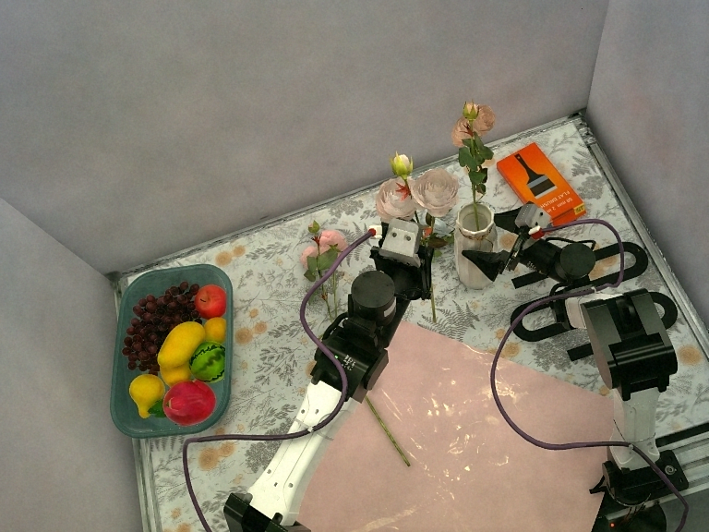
Operator: Depth reading at the dark red grapes located at (x=154, y=338) in m?
Robot: I'd say 1.39m.
Operator: What's the depth to the pale pink rose stem located at (x=423, y=192) in m?
Robot: Maybe 0.87m.
Operator: What's the 3D distance the dark red grapes located at (x=154, y=338) to the surface at (x=424, y=521) in m?
Robot: I get 0.65m.
Operator: what depth is the peach rose stem located at (x=470, y=134) at
I need it in m.
Robot: Depth: 1.03m.
